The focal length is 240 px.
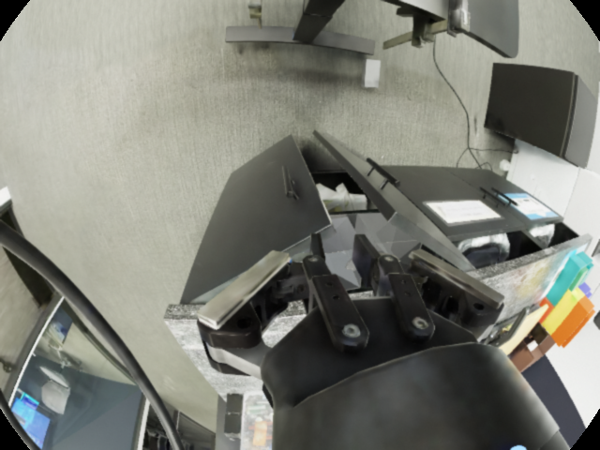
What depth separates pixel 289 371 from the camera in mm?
63

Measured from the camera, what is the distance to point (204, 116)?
94.6cm

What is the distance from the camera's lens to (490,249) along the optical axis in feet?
2.242

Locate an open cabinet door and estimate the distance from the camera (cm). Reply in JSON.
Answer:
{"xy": [366, 180], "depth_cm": 42.9}

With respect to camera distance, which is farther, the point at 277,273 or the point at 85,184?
the point at 85,184

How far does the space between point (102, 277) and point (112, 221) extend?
57.6 cm

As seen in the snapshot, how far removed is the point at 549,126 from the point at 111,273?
2711mm

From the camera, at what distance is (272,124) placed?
100.4 centimetres

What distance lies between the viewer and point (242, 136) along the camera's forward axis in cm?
101.6

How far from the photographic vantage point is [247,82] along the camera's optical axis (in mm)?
895

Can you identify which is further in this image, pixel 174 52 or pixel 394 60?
pixel 394 60

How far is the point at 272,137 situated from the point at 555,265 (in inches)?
47.95

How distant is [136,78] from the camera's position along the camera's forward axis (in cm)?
78.9

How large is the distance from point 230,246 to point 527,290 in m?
0.816

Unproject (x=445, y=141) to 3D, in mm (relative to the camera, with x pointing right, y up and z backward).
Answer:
(800, 461, -1109)

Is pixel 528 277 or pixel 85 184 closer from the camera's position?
pixel 528 277

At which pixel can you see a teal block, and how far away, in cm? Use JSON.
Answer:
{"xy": [563, 281], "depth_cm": 46.9}

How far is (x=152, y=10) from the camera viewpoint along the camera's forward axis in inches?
24.79

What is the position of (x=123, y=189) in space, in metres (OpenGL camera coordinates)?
(-0.953, 0.190, -1.056)
